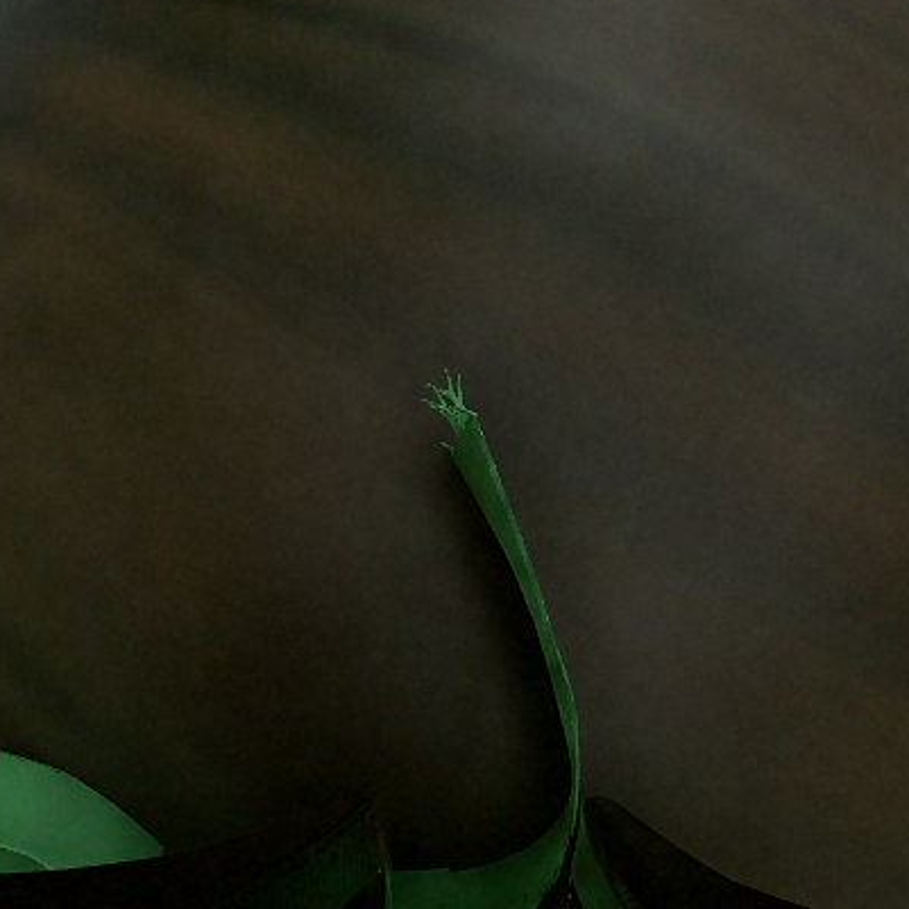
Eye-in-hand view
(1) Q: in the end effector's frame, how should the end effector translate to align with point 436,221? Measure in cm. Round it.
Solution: Approximately 1 centimeter to the left and 9 centimeters up.
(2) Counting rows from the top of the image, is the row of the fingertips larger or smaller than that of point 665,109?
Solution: The row number is larger for the fingertips.
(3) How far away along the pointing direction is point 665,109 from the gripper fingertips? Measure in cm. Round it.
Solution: Something like 3 centimeters.
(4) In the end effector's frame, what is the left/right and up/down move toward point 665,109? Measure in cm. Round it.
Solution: 3 centimeters to the right and 12 centimeters up should do it.
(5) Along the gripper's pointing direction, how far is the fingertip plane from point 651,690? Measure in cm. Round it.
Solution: That'd be 1 centimeter.
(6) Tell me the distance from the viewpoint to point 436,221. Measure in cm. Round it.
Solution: Depth: 9 centimeters.
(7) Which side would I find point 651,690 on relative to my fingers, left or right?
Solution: For point 651,690, it's right.
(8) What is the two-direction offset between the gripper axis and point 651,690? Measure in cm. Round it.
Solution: The in-plane displacement from the gripper axis to point 651,690 amounts to 2 centimeters to the right and 2 centimeters up.
